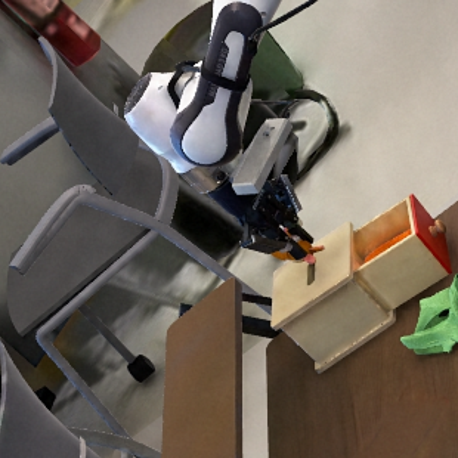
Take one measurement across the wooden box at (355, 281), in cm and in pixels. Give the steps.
Real size ≈ 28.2 cm
Endpoints: (285, 331), (442, 221)
Size in the image = √((442 - 285)² + (331 - 221)²) = 192 px
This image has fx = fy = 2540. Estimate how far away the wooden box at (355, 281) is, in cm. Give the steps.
Distance from the camera = focal length × real size / size in the image = 2540 × 28.2 / 192 = 373.1 cm
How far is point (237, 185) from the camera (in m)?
3.585
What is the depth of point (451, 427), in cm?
341.2
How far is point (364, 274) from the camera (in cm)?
370.4
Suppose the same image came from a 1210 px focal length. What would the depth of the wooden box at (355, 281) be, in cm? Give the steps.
Distance from the camera = focal length × real size / size in the image = 1210 × 28.2 / 192 = 177.7 cm
